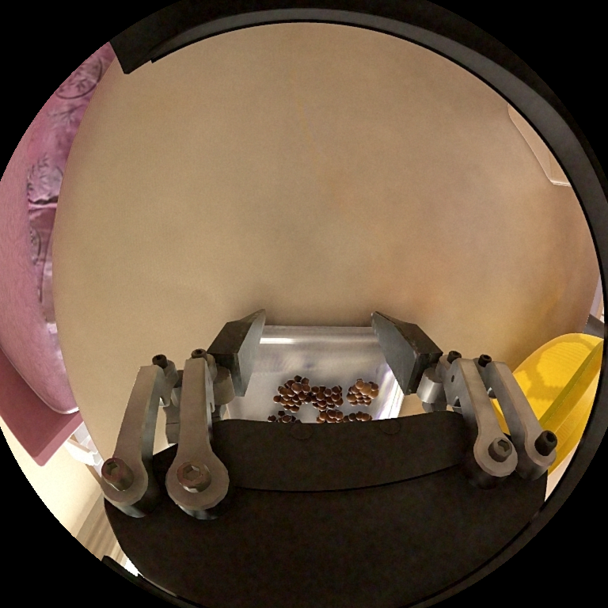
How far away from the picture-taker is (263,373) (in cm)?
15.7

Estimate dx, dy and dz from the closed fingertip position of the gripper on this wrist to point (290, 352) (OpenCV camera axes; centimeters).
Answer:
(-1.8, 2.7, 1.6)

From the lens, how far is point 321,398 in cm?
15.2

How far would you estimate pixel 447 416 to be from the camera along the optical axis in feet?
0.134

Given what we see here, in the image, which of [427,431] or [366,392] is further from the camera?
[366,392]

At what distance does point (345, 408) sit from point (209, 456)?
159 mm

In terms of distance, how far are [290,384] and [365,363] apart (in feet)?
0.182

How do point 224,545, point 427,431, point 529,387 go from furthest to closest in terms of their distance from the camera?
point 529,387
point 427,431
point 224,545

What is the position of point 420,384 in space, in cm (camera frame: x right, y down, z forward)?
(4.3, 3.0, 7.2)

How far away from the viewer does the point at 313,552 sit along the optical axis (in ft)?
0.058

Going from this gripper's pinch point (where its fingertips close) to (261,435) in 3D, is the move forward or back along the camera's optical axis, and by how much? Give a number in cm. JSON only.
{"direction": "back", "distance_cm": 9.6}

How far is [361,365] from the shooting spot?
155 mm

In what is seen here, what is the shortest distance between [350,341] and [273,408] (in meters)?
0.083

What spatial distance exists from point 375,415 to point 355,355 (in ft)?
0.217

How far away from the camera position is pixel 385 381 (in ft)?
0.525

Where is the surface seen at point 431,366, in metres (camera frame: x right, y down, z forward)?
(0.049, 0.024, 0.075)

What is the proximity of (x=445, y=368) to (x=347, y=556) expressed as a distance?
6.4 cm

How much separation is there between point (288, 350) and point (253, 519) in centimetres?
12.8

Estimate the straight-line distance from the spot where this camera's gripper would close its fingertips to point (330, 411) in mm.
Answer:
81

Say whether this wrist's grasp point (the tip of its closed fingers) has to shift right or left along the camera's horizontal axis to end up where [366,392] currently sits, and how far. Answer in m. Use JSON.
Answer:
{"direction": "right", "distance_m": 0.035}

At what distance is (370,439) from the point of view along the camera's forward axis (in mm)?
38

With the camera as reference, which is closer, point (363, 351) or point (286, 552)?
point (286, 552)

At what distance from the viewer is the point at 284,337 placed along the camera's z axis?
144 mm

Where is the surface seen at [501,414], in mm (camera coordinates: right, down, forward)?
(169, 94, 124)

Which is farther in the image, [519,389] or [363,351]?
[363,351]

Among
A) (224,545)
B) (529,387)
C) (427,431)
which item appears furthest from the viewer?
(529,387)

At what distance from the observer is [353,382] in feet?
0.524
